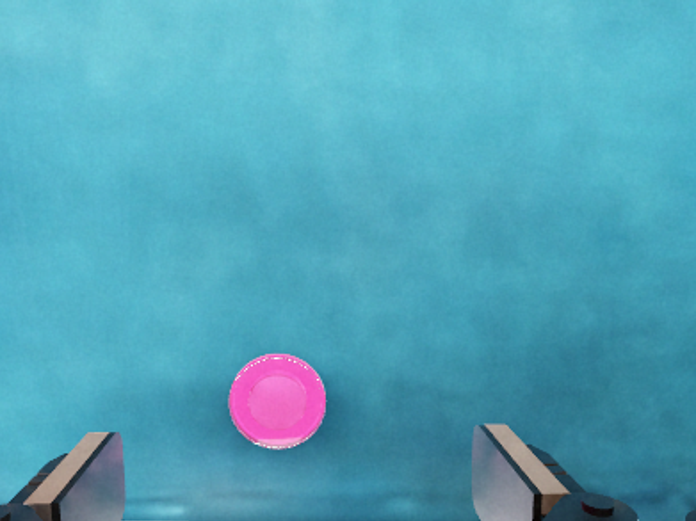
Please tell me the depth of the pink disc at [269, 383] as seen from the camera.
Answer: 7.1 in
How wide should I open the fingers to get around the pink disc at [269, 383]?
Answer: 1.1 in
